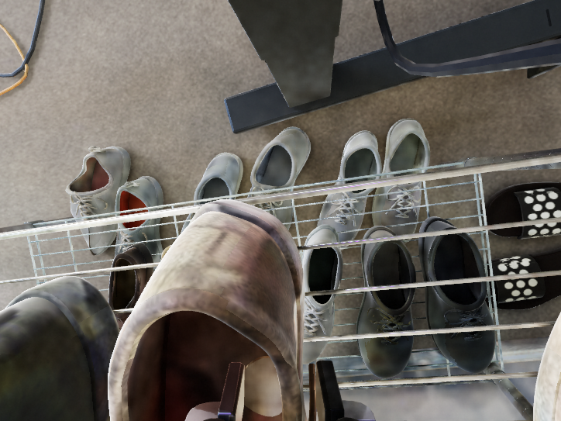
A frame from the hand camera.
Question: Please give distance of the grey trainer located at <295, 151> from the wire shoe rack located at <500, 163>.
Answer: roughly 52.8 centimetres

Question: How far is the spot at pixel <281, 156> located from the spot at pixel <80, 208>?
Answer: roughly 46.9 centimetres

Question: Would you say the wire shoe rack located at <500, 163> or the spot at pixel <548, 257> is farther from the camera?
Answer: the spot at pixel <548, 257>

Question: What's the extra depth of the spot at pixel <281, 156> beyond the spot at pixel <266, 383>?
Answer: roughly 57.1 centimetres

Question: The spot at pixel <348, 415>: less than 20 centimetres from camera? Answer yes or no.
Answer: yes

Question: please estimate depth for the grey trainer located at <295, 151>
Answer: roughly 70.6 centimetres

